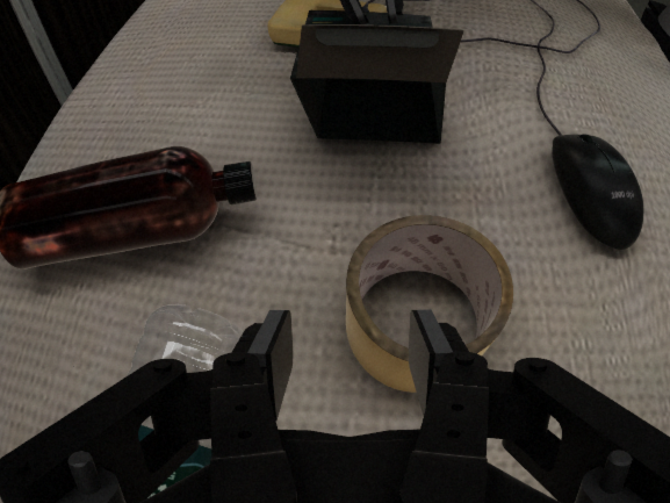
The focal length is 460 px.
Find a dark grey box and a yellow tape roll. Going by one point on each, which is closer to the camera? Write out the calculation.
Dark grey box: pixel (401, 99), depth ≈ 39.7 cm
Yellow tape roll: pixel (436, 250), depth ≈ 27.8 cm
Comparison: 27.8 < 39.7
Closer to the camera: yellow tape roll
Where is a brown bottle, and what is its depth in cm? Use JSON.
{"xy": [138, 202], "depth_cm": 26.2}
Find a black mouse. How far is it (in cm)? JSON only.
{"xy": [598, 207], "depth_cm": 29.9}
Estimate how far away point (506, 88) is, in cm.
41.6
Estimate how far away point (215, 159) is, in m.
0.360
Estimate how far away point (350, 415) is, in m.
0.252
